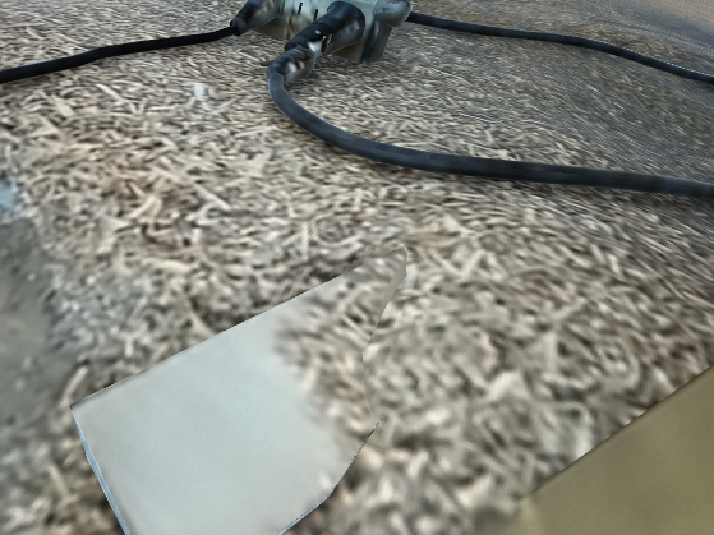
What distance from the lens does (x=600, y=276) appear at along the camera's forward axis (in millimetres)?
158

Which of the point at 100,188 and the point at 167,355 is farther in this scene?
the point at 100,188

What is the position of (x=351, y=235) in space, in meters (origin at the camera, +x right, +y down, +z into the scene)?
(-0.005, -0.011, 0.162)

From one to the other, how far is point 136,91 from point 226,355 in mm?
163

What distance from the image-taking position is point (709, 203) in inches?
10.66

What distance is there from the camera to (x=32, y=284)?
0.135m

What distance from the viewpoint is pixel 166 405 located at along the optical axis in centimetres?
9.3

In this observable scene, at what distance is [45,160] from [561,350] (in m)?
0.201

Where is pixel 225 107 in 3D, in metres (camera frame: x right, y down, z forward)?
(-0.069, -0.078, 0.213)

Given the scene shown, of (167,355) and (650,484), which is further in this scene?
(167,355)

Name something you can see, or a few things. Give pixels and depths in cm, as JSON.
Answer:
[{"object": "black electrical plug", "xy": [273, 4], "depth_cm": 30.2}, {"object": "black extension cord", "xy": [323, 130], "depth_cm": 20.1}, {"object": "white power strip", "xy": [385, 10], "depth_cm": 28.8}]

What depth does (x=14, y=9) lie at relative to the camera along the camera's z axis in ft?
0.812

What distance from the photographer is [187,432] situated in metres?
0.091

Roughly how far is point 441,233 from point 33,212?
0.156m

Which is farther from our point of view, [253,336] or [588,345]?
[588,345]

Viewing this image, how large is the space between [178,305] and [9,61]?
17.2 centimetres

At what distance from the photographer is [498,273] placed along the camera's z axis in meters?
0.147

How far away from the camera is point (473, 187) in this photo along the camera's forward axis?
19.5 centimetres
